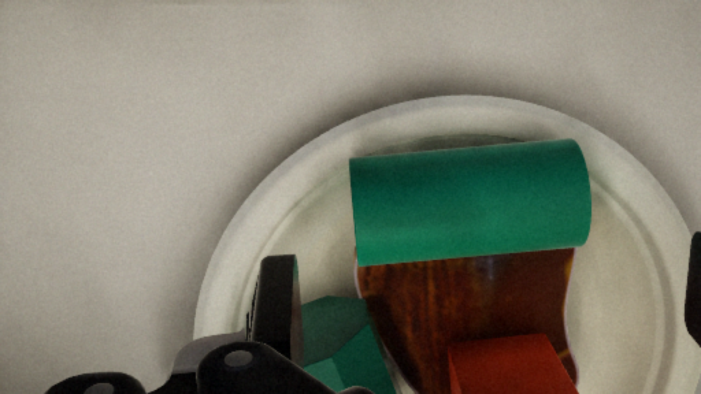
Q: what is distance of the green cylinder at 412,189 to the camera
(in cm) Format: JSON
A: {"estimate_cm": 20.8}
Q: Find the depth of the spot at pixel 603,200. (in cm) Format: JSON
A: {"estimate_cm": 23.7}
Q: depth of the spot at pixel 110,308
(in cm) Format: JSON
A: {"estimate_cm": 25.0}
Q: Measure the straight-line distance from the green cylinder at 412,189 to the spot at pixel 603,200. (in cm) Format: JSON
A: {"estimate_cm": 6.4}
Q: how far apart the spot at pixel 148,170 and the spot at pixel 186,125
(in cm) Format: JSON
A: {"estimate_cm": 1.8}
